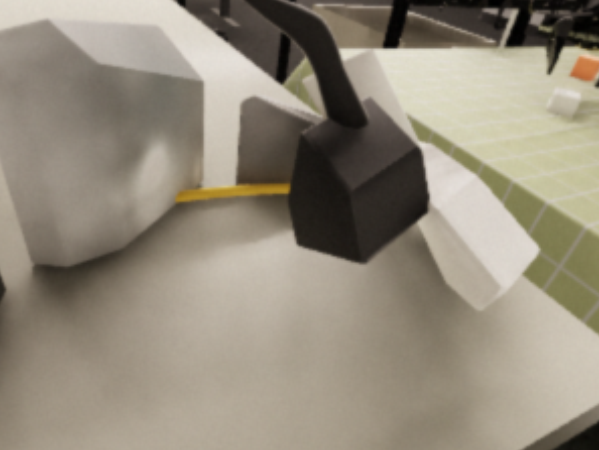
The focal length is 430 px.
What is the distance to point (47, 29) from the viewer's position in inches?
4.44

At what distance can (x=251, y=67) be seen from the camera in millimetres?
360

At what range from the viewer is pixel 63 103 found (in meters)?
0.119

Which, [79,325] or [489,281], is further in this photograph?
[79,325]

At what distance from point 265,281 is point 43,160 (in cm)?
8.3

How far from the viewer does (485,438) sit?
122 mm

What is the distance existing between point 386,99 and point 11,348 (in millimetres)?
134

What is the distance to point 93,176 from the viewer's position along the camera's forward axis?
0.448ft

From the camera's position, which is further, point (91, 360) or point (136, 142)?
point (136, 142)

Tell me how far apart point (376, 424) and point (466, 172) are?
0.236ft

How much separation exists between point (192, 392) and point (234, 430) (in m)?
0.016

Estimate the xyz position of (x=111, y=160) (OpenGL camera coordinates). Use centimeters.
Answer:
(-6.2, 2.1, -13.8)

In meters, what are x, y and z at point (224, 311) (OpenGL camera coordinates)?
(-0.026, -0.029, -0.144)

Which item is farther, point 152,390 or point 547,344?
point 547,344

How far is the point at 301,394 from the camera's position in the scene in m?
0.123

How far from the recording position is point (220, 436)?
10.9 cm

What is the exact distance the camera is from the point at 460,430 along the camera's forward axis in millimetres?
122
